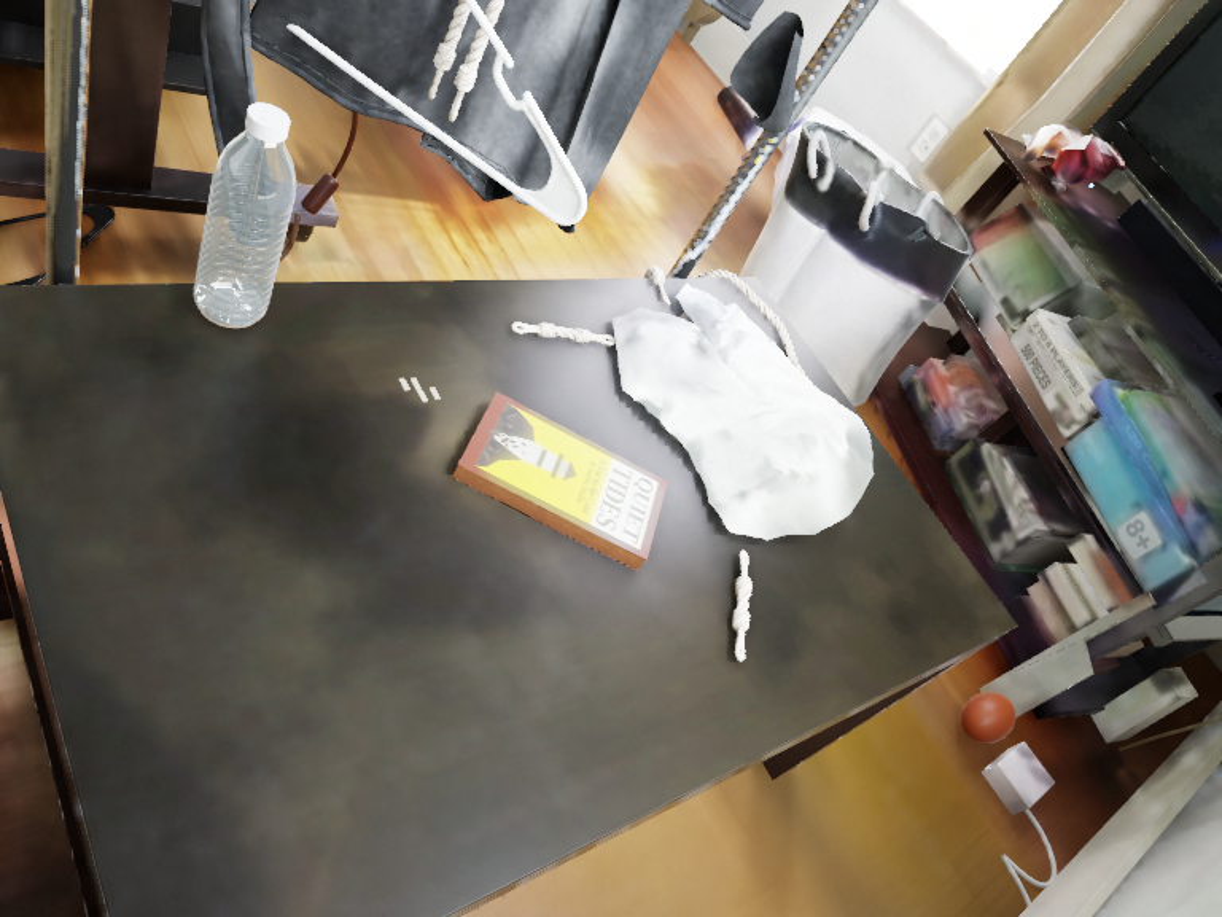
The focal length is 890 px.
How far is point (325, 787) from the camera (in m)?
0.579
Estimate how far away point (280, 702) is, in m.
0.599
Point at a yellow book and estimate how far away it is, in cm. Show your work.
Pixel: (599, 491)
Edges: (474, 434), (655, 528)
Size in the image = √((655 - 474)² + (528 - 434)²) = 204 px
True size ≈ 18.8 cm
Depth = focal length · true size / size in the image = 890 · 18.8 / 204 = 82.0 cm
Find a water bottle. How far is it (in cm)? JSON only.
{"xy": [233, 255], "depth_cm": 70.4}
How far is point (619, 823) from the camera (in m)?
0.656
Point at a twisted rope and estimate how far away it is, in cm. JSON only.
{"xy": [439, 59], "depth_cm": 75.5}
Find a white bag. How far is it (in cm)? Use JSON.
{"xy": [719, 406], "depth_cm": 95.0}
